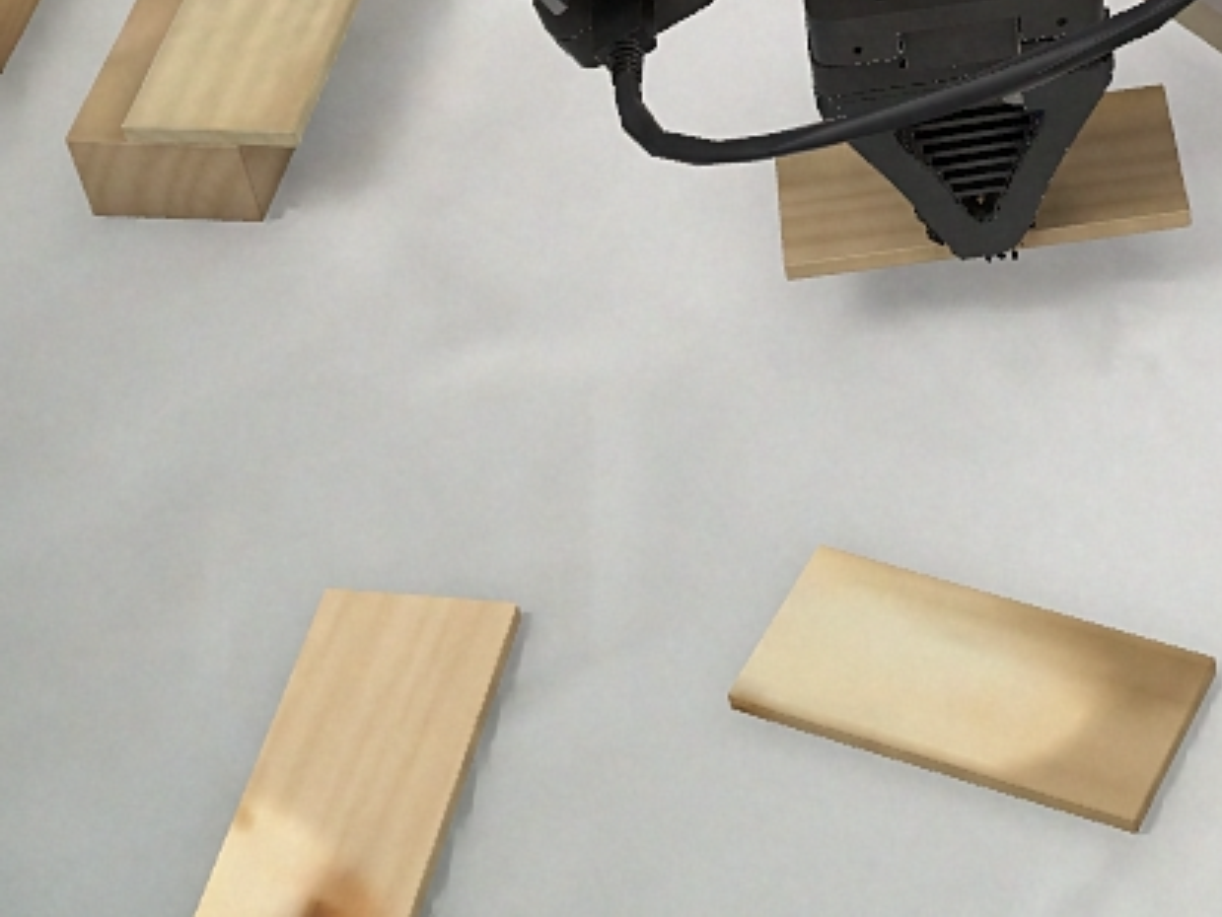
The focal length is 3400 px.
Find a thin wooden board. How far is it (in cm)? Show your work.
Location: (1111, 705)
Edge pixels: (772, 621), (1180, 747)
Span in pixels = √((1180 − 772)² + (747 − 621)²) = 427 px
Actual span ≈ 9.9 cm
Distance = focal length × actual span ÷ span in pixels = 3400 × 9.9 ÷ 427 = 78.8 cm
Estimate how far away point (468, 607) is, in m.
0.78
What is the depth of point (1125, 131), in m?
0.84
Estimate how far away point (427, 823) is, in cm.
73.9
